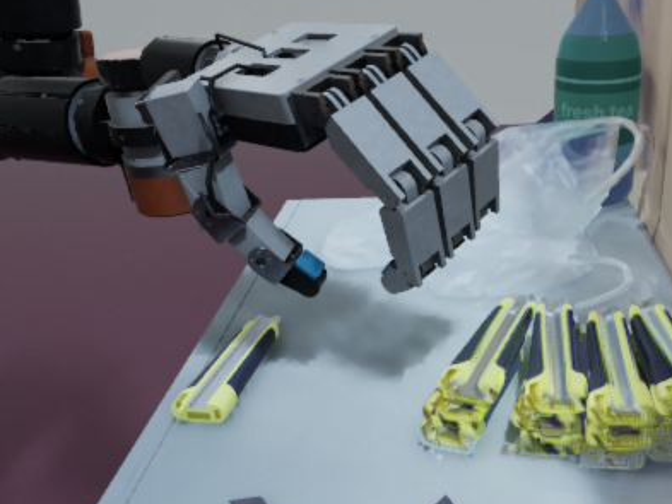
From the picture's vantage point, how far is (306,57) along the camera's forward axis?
51.2 centimetres

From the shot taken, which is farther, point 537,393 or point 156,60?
point 156,60

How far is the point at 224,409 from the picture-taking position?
533 millimetres

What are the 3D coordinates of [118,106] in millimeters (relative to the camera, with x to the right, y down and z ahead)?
(-170, -114, 682)

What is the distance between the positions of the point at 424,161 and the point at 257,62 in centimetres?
14.1

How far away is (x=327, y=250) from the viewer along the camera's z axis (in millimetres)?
782

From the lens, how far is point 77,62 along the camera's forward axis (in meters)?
0.879

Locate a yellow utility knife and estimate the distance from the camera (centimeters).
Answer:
[493,347], 50.8 centimeters

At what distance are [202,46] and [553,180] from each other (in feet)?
1.256

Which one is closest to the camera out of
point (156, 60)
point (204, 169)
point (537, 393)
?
point (537, 393)

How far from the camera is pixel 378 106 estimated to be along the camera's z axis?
467 mm

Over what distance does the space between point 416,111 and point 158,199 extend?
308mm

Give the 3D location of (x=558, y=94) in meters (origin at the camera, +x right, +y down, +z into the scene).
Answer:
(0.238, -0.169, 0.832)

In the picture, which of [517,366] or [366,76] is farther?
[517,366]

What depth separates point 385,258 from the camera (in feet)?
2.467

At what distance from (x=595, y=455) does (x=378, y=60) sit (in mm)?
267

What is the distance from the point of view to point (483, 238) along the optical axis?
0.771 meters

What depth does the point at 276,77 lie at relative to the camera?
1.625ft
